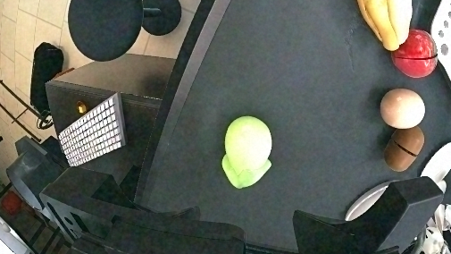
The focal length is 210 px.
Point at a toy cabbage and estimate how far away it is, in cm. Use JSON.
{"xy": [248, 131], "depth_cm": 17.5}
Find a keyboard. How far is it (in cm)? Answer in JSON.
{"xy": [96, 123], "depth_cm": 52.7}
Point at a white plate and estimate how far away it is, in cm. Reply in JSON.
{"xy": [435, 166], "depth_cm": 21.8}
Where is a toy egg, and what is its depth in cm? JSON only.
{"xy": [408, 114], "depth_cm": 14.8}
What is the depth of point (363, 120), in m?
0.201
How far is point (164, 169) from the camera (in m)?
0.253
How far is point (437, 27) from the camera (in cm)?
12.4
